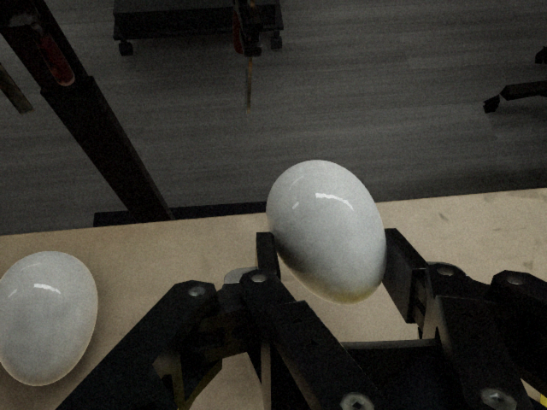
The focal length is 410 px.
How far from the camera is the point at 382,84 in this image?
151.3 cm

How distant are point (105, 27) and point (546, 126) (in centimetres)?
170.9

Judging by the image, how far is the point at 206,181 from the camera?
1.32 metres

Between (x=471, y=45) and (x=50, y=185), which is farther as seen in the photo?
(x=471, y=45)

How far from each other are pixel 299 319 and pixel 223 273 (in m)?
0.14

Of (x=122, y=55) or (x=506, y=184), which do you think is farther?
(x=122, y=55)

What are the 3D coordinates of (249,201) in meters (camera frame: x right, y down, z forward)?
(-0.075, -0.012, 1.292)

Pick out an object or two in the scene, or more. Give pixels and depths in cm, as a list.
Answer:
- egg (316,241): 14.8 cm

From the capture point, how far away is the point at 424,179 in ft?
4.38

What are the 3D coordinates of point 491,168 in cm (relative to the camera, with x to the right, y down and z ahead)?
(73.1, -12.2, 135.8)

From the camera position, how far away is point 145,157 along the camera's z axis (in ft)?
4.46

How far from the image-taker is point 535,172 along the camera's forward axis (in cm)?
135.4

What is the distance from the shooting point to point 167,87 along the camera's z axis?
1494 mm

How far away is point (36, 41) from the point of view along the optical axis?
48.8 centimetres

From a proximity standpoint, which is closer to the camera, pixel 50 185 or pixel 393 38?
pixel 50 185

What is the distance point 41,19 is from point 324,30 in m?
1.31

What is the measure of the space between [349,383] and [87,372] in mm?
177

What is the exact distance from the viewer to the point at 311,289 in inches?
6.23
